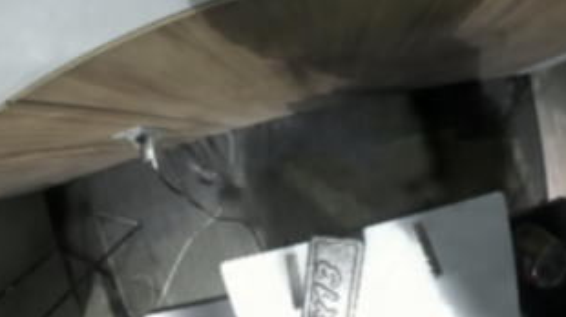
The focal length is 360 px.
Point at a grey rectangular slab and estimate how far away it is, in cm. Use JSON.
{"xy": [324, 303], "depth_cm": 32.4}
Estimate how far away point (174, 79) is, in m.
0.402
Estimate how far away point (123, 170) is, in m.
1.176
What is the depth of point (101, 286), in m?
1.265
